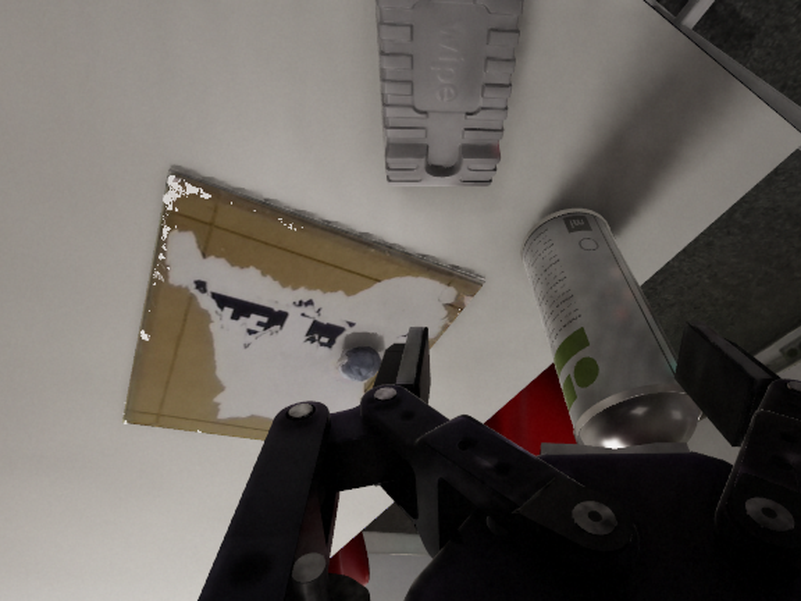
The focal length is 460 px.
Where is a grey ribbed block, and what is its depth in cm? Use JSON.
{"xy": [434, 103], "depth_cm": 19.4}
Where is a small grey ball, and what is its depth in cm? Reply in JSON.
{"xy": [363, 366], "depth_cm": 36.6}
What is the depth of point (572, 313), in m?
0.254
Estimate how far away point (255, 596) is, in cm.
6.4
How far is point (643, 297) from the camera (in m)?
0.262
